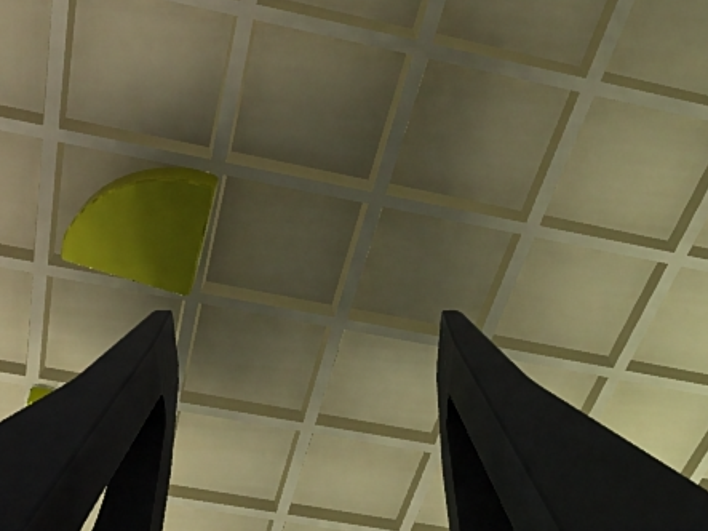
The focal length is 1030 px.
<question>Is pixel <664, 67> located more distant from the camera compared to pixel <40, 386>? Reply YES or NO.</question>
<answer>NO</answer>
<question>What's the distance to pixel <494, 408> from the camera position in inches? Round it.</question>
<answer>5</answer>
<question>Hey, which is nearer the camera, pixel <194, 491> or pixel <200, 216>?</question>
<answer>pixel <200, 216></answer>
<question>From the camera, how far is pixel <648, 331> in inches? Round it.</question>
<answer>8</answer>
